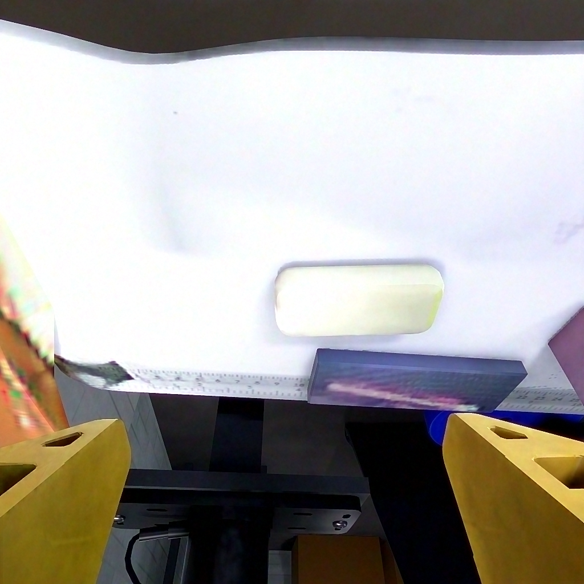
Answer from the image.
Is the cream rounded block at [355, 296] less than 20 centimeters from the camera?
Yes

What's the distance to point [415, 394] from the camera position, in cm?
Approximately 19 centimeters

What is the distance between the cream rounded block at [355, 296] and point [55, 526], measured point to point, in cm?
Approximately 10 centimeters

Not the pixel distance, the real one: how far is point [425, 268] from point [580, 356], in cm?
Approximately 8 centimeters

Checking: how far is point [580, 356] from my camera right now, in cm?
Approximately 15 centimeters

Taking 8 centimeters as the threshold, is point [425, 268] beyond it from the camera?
Yes

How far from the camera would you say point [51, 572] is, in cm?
Approximately 6 centimeters

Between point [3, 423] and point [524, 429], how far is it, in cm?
Approximately 22 centimeters

